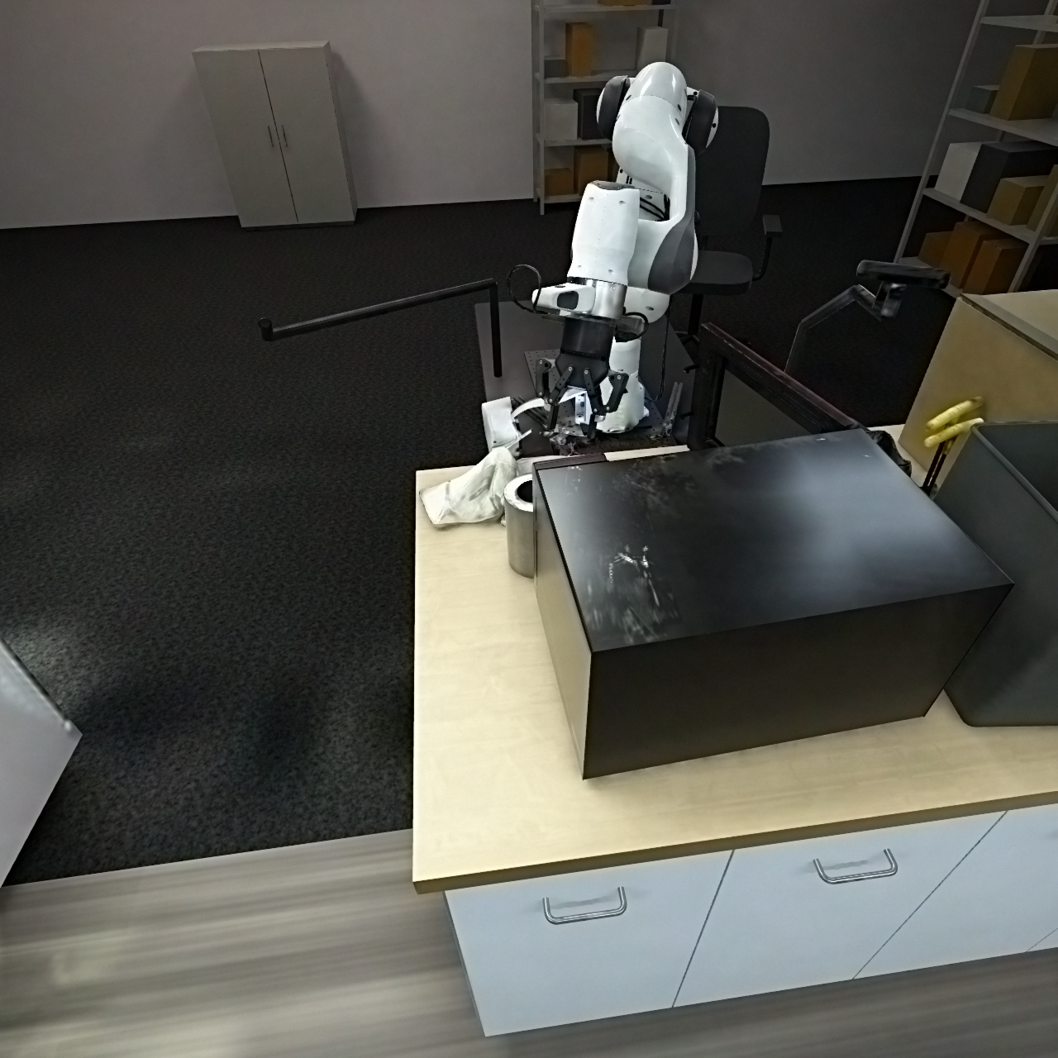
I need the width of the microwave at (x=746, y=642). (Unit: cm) I'd say 51.0 cm.
